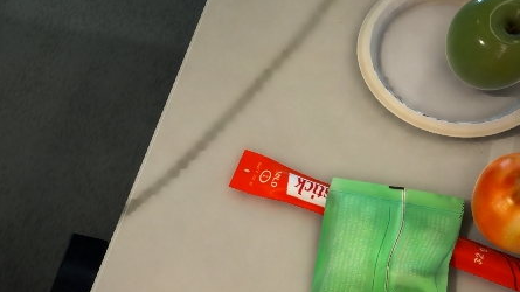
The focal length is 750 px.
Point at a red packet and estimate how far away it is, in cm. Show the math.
Location: (251, 179)
Opposite edges: (237, 167), (325, 199)
Apparent size = sqrt((325 - 237)^2 + (199 - 167)^2) = 94 px
Actual size: about 7.1 cm
Depth = focal length * actual size / apparent size = 750 * 7.1 / 94 = 56.6 cm
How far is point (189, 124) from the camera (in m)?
0.590
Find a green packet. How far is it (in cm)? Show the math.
Location: (388, 266)
Opposite edges: (319, 244), (448, 266)
Apparent size = sqrt((448 - 319)^2 + (266 - 244)^2) = 131 px
Actual size: about 8.8 cm
Depth = focal length * actual size / apparent size = 750 * 8.8 / 131 = 50.4 cm
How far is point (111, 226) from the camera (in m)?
1.499
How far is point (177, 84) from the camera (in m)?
0.607
